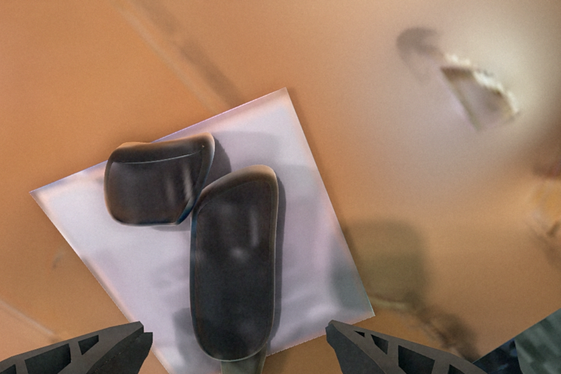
If the end effector should aim straight at point (149, 239), what in-plane move is needed (millimeters)?
Answer:
left 35, then up 23
Align with point (320, 289): left or right?
Answer:
right
Estimate the distance from the camera to point (149, 239). Give it in millimeters. Just the number.
Answer:
148
